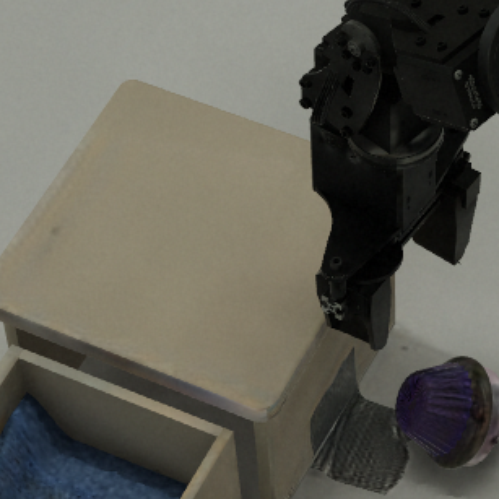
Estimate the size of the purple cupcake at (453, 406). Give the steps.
Real size ≈ 5.0 cm
Endpoints: (416, 371), (494, 445)
Apparent size = sqrt((494 - 416)^2 + (445 - 371)^2) = 108 px
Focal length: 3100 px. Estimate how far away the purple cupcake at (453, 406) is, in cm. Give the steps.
Depth = focal length * real size / apparent size = 3100 * 5.0 / 108 = 143.5 cm
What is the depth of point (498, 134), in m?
1.577
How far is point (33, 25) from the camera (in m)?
1.633
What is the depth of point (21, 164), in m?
1.574
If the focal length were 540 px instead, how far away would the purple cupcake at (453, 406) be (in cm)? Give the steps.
Depth = focal length * real size / apparent size = 540 * 5.0 / 108 = 25.0 cm
